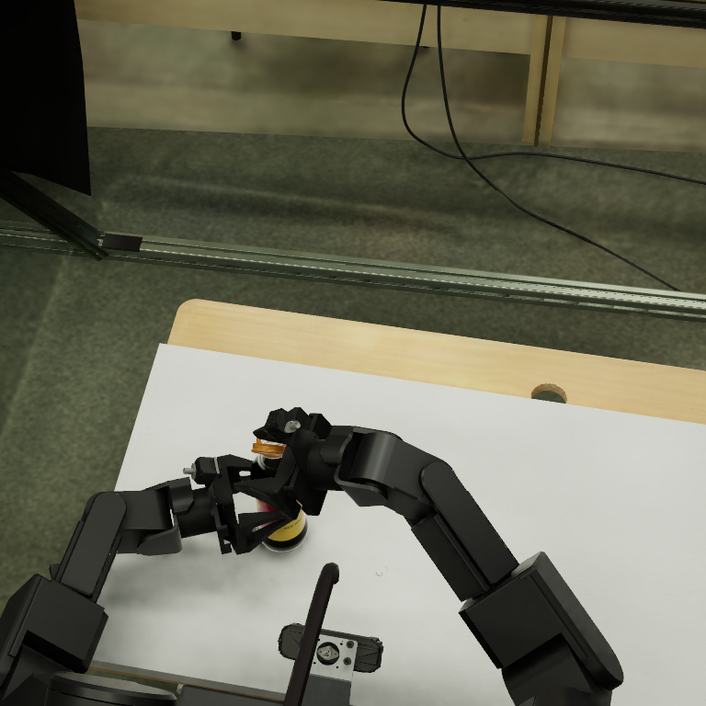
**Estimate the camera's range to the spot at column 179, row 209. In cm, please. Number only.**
345

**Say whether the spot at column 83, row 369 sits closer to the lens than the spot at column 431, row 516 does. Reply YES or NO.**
NO.

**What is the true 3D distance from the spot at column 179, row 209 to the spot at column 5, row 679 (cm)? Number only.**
168

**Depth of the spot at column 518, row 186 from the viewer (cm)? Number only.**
348

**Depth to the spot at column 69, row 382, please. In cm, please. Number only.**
320

